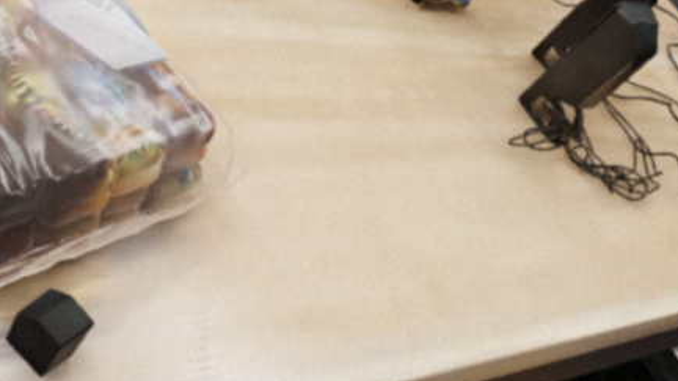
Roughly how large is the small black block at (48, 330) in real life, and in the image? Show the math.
Physical size ≈ 4.5 cm
Edge pixels: (21, 355), (78, 303)
Size in the image = √((78 - 21)² + (355 - 303)²) = 77 px
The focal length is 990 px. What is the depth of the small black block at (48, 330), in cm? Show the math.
Depth = focal length · physical size / size in the image = 990 · 4.5 / 77 = 57.9 cm
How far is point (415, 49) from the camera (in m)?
1.067
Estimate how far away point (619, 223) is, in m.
1.027
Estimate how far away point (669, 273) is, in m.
1.008
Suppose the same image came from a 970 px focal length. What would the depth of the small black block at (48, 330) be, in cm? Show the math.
Depth = focal length · physical size / size in the image = 970 · 4.5 / 77 = 56.7 cm
